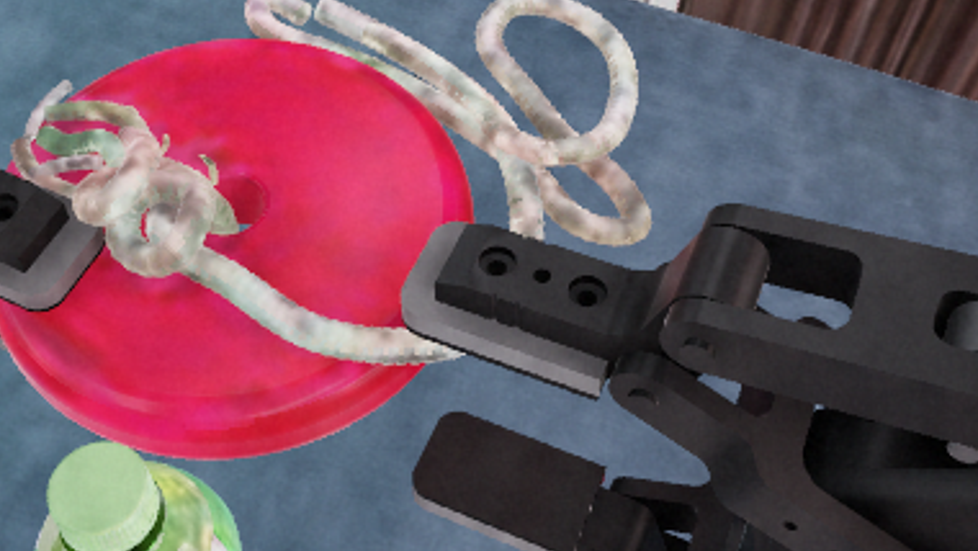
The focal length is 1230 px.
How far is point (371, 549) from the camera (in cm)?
56.1
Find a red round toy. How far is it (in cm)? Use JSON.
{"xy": [292, 320], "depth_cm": 22.2}
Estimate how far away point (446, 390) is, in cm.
61.0
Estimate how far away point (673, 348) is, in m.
0.182
